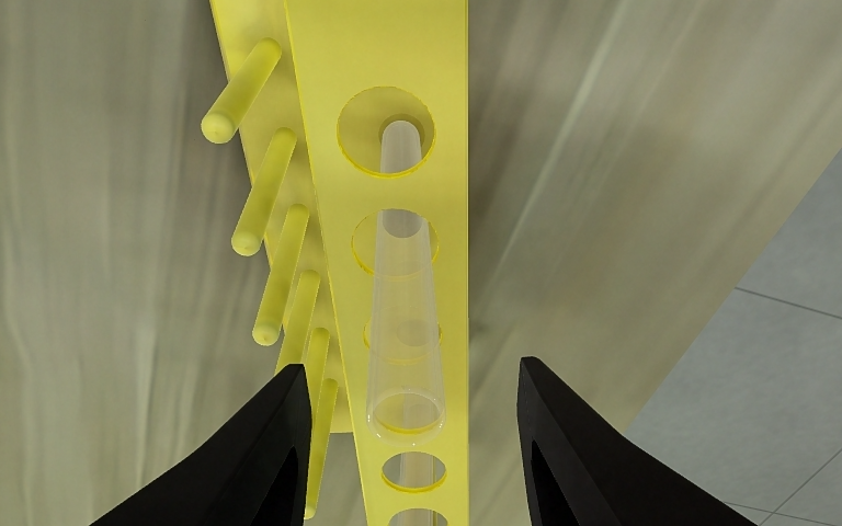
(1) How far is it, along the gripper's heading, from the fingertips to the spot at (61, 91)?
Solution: 14.3 cm or so.
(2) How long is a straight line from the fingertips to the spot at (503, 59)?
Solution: 14.7 cm, roughly.
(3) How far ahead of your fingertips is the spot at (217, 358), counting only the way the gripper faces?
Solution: It's 14.9 cm.
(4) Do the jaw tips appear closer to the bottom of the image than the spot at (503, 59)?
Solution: Yes.
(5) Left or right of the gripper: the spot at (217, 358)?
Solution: Left, I think.
